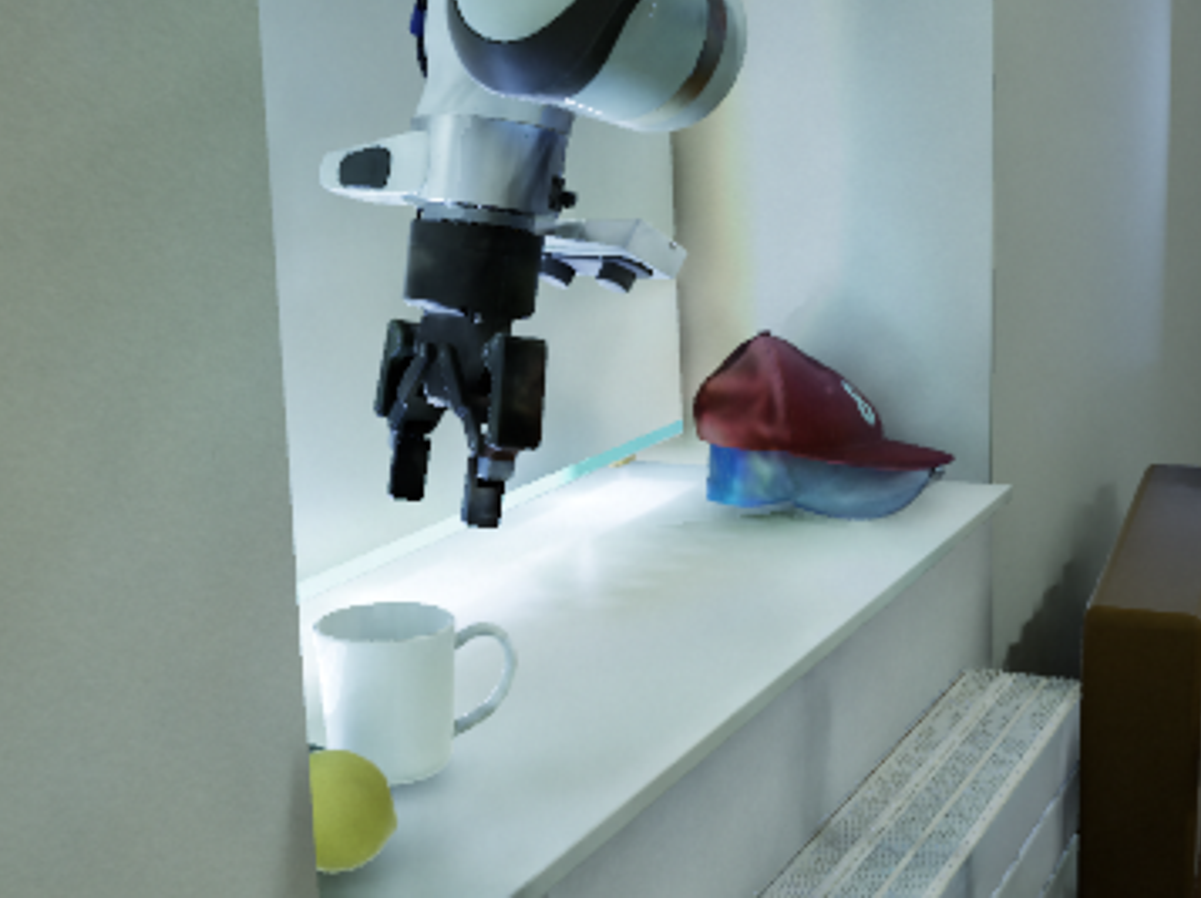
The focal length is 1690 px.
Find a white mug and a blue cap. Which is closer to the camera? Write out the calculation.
White mug: at (408, 691), depth ≈ 105.8 cm
Blue cap: at (758, 472), depth ≈ 173.5 cm
Compare the depths: 105.8 < 173.5
Closer: white mug
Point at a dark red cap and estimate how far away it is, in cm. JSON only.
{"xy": [819, 408], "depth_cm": 171.2}
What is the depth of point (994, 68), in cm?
175.5
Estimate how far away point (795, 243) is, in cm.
189.9
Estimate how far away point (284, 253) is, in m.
1.340
